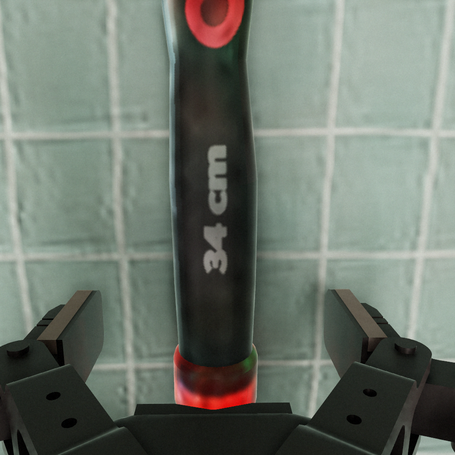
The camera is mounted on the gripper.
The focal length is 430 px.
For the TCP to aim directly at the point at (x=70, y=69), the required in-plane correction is 4.9 centimetres to the left and 8.3 centimetres up.
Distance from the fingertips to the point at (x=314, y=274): 4.4 centimetres.
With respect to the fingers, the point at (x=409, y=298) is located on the right.
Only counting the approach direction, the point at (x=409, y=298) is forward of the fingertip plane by 2.0 centimetres.
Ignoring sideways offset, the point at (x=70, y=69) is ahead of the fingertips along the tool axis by 1.9 centimetres.
